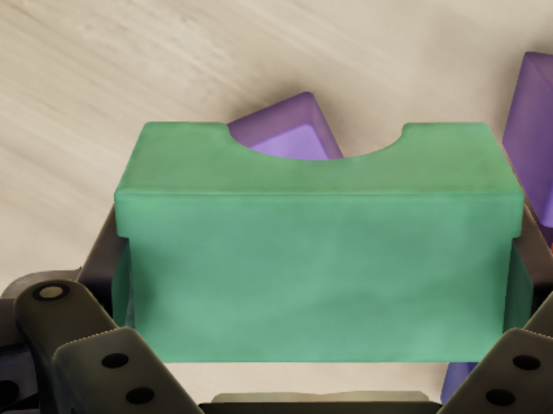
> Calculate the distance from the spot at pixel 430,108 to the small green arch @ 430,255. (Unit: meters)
0.187 m.
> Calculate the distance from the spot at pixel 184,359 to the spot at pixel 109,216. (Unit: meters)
0.031 m.
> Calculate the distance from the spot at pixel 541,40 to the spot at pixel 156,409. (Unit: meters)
0.265 m.
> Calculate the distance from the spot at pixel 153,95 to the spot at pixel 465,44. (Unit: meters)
0.118 m.
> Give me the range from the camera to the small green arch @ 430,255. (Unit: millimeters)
172 mm.
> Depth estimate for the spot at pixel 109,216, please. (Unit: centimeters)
18.1 cm.
